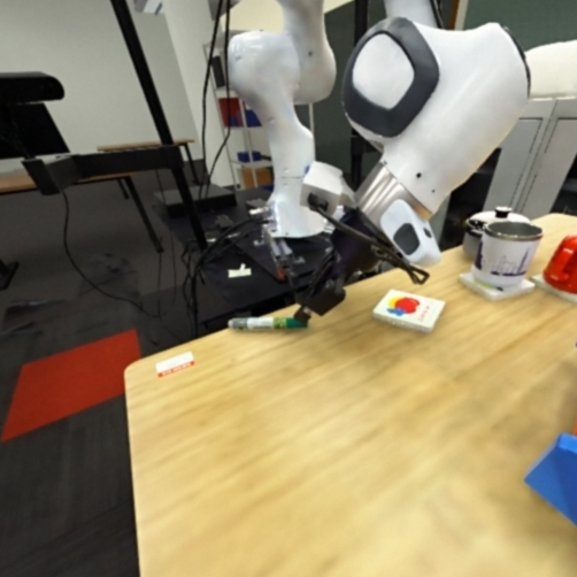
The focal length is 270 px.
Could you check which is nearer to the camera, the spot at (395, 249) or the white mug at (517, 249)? white mug at (517, 249)
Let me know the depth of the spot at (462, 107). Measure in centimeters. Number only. 26.9
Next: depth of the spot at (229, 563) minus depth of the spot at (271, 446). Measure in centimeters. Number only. -8.8
